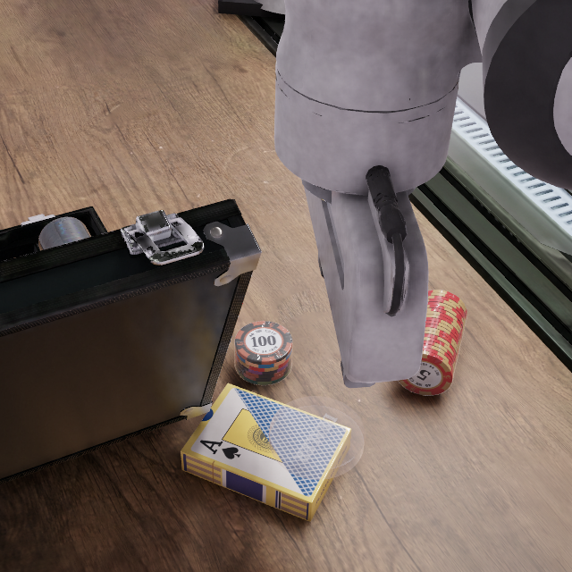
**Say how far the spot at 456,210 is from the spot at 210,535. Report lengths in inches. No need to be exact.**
15 in

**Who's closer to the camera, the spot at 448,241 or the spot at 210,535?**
the spot at 210,535

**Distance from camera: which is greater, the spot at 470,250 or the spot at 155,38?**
the spot at 155,38

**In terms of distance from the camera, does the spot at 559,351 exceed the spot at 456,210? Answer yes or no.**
no

